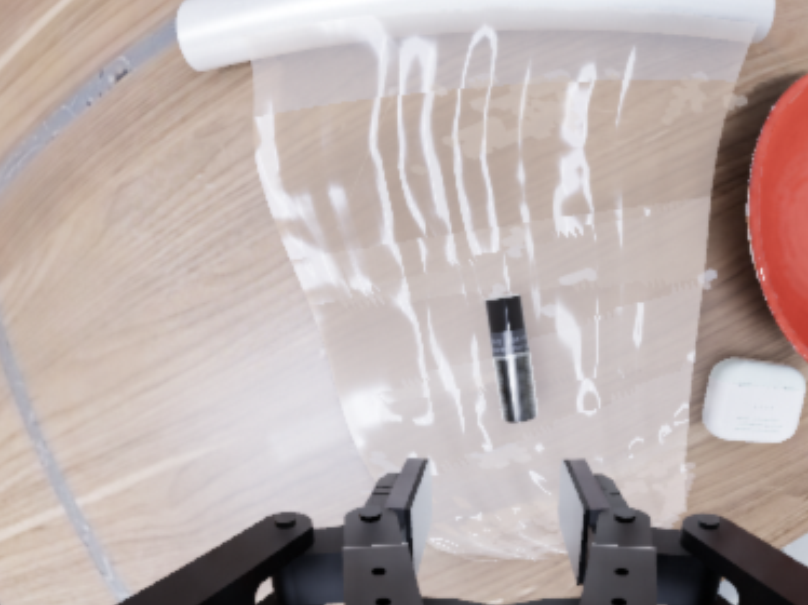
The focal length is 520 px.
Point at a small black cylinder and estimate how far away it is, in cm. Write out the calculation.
Pixel: (519, 364)
Edges: (502, 296), (520, 421)
Size in pixels = sqrt((520 - 502)^2 + (421 - 296)^2) = 126 px
Physical size ≈ 6.1 cm
Depth = focal length * physical size / size in pixels = 520 * 6.1 / 126 = 25.2 cm
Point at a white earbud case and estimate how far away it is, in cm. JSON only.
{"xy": [750, 398], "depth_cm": 24.7}
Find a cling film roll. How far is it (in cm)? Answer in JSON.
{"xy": [204, 37], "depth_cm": 21.4}
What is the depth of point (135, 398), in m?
0.276
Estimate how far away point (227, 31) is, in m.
0.213
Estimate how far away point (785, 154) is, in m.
0.239
